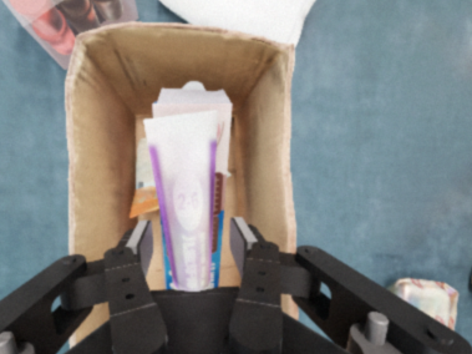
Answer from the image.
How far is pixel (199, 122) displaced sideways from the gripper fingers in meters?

0.007 meters right

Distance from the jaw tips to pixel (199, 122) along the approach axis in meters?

About 0.036 meters

